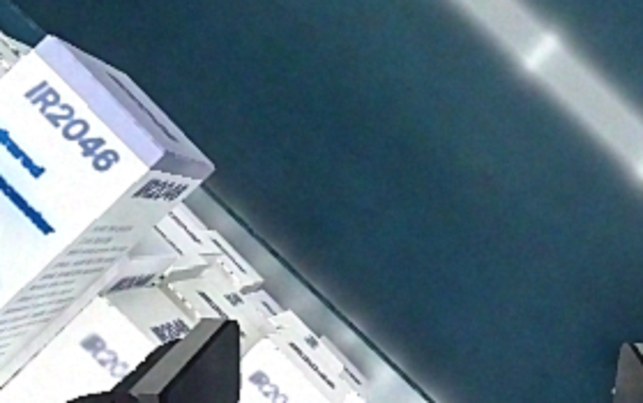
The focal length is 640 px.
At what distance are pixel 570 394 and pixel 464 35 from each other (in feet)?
0.839

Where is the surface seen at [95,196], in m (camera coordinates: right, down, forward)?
(-0.063, -0.001, 0.201)

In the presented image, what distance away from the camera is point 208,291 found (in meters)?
0.327

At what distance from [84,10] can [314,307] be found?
0.832 feet

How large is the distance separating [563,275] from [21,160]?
1.072ft

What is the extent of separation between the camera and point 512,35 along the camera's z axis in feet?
1.393

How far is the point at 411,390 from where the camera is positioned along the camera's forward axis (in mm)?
412

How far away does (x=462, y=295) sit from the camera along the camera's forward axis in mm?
419

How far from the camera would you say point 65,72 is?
0.670ft

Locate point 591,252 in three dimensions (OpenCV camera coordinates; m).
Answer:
(0.184, 0.034, 0.406)

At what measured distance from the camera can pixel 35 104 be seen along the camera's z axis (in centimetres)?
20.5

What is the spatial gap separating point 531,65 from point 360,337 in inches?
8.56

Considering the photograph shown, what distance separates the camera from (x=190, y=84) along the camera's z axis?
461mm

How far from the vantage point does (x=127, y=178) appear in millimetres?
200

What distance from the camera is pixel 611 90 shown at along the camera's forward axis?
0.410 metres

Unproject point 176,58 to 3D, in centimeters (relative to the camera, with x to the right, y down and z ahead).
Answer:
(-9.2, -9.5, 46.4)
